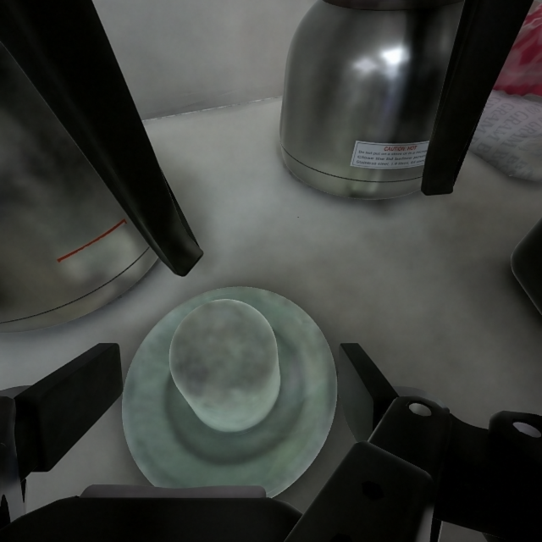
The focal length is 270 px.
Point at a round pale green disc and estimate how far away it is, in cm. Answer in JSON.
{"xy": [268, 375], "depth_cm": 10.0}
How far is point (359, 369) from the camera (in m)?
0.083
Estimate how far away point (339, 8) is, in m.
0.178
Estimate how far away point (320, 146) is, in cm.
21.8
